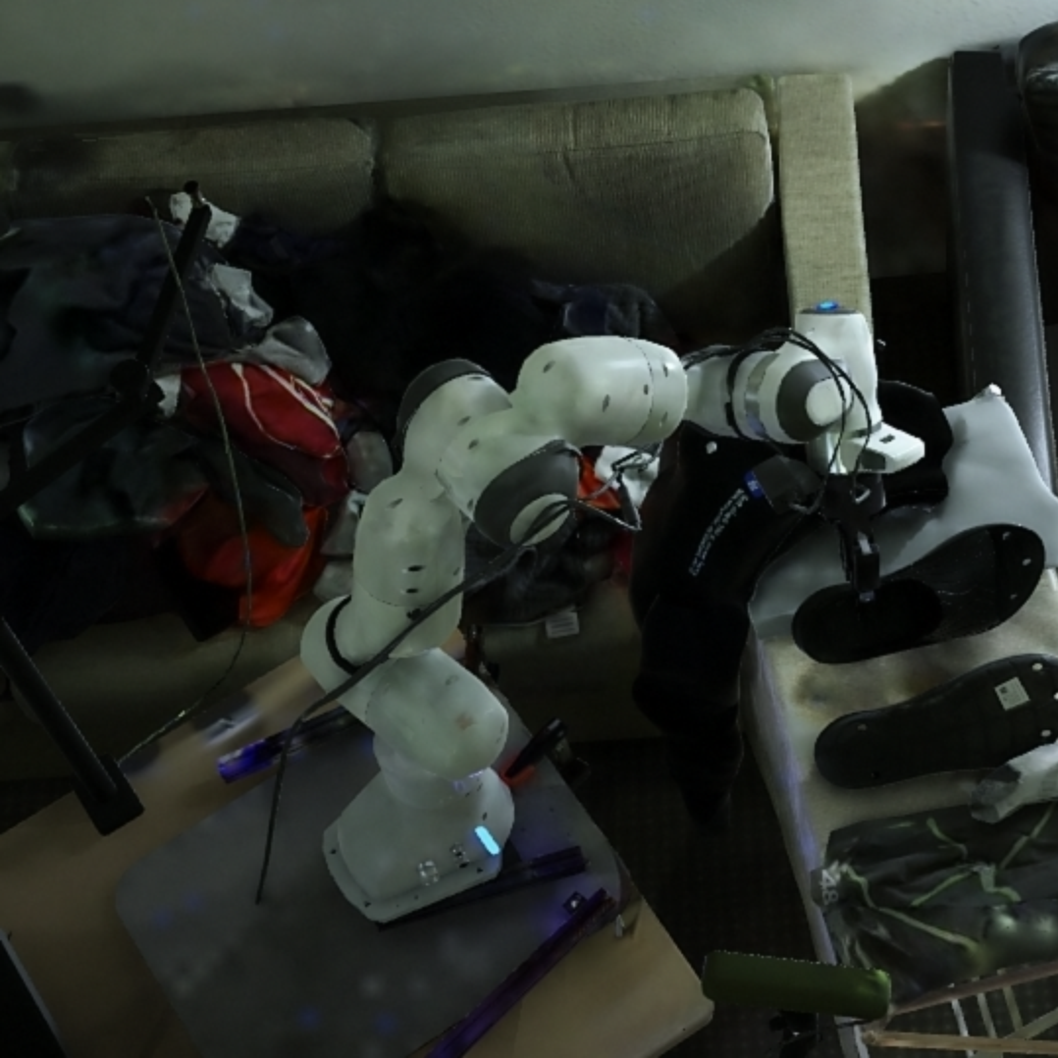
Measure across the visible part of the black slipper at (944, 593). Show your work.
Actual size ≈ 29.9 cm
Edge pixels: (803, 652), (1045, 551)
Apparent size = √((1045 - 803)² + (652 - 551)²) = 262 px
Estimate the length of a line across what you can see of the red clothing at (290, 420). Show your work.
Actual size ≈ 24.7 cm
Edge pixels: (218, 360), (349, 470)
Apparent size = √((349 - 218)² + (470 - 360)²) = 171 px
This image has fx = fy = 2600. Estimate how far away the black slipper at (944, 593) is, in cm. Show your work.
Depth = focal length × actual size / apparent size = 2600 × 29.9 / 262 = 296.7 cm
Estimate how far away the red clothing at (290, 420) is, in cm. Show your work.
Depth = focal length × actual size / apparent size = 2600 × 24.7 / 171 = 375.6 cm
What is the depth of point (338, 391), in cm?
376.3
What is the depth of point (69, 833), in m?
3.10
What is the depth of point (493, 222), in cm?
375.0
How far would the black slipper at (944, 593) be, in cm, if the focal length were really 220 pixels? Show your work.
Depth = focal length × actual size / apparent size = 220 × 29.9 / 262 = 25.1 cm
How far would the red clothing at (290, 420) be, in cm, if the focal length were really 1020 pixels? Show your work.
Depth = focal length × actual size / apparent size = 1020 × 24.7 / 171 = 147.3 cm
